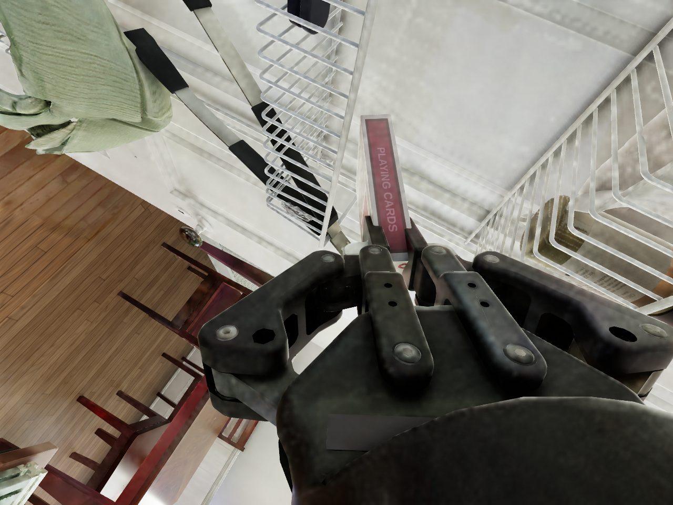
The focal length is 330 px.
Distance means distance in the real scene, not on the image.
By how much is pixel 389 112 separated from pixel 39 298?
5.727 ft

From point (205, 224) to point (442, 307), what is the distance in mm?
688

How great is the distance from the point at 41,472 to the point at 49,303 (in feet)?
3.74

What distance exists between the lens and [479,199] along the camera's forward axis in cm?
33.4

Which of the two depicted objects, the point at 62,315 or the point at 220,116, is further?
the point at 62,315

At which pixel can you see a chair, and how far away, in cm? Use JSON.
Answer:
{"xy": [207, 301], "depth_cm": 189.1}

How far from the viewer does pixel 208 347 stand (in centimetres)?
8.1

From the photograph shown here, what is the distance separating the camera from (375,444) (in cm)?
6.1

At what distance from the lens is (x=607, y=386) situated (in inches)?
2.94

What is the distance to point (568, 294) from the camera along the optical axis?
102mm

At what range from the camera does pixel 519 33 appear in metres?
0.22

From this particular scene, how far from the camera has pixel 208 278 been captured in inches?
76.25

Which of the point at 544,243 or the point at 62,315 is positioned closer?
the point at 544,243

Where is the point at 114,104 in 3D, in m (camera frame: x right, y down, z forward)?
(-0.212, -0.141, 0.311)

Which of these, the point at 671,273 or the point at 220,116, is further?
the point at 220,116

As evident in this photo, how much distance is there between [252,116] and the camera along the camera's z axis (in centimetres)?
39.4

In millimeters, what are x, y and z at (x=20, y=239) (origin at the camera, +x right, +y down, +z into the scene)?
(-1169, -48, 1204)

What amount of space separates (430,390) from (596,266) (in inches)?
6.26
